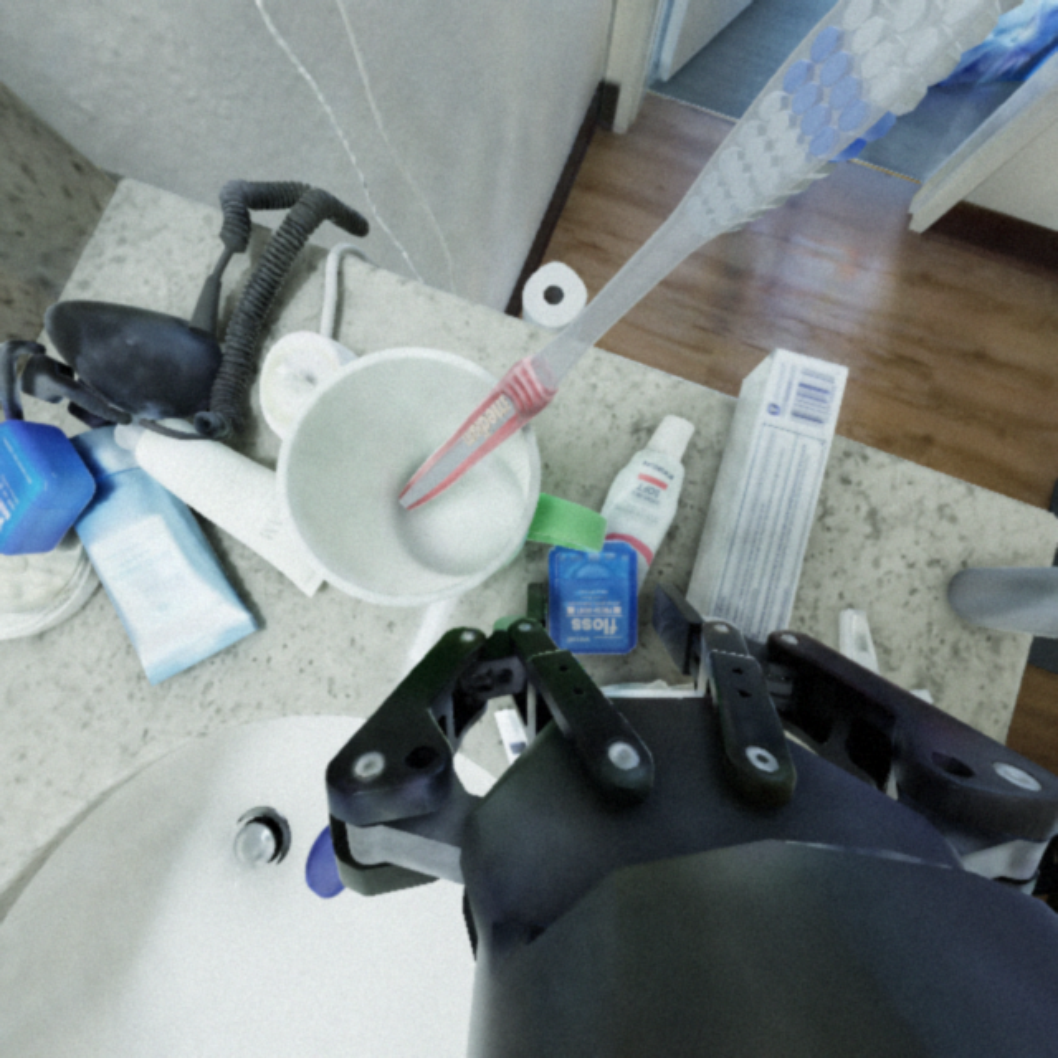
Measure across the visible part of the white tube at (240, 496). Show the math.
Actual span ≈ 3.4 cm
Edges: (219, 525), (264, 466)
Span in the image = √((264 - 219)² + (525 - 466)²) = 74 px
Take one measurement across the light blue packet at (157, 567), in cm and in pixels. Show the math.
Actual span ≈ 9.5 cm
Edges: (109, 477), (206, 657)
Span in the image = √((206 - 109)² + (657 - 477)²) = 204 px
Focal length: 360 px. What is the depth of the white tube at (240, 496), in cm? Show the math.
Depth = focal length × actual span / span in the image = 360 × 3.4 / 74 = 16.5 cm
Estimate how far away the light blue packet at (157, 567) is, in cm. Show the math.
Depth = focal length × actual span / span in the image = 360 × 9.5 / 204 = 16.8 cm
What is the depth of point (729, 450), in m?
0.184
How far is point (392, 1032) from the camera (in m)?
0.282
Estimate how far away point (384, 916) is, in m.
0.294
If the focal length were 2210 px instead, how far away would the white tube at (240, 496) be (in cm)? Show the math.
Depth = focal length × actual span / span in the image = 2210 × 3.4 / 74 = 101.5 cm
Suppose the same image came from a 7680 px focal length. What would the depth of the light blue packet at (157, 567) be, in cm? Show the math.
Depth = focal length × actual span / span in the image = 7680 × 9.5 / 204 = 357.6 cm
